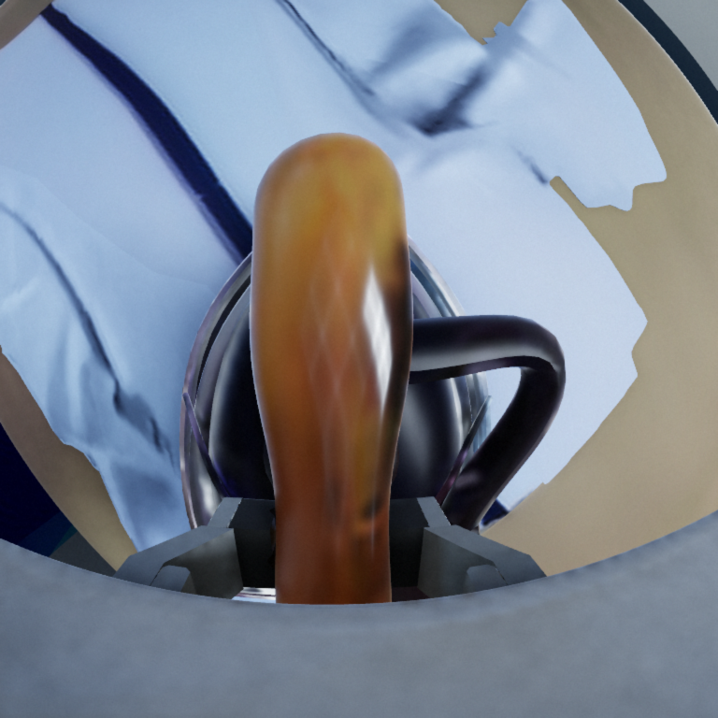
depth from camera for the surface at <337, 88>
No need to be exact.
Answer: 18 cm
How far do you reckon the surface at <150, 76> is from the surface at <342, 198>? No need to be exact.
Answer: 26 cm
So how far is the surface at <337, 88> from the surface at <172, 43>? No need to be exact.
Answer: 15 cm
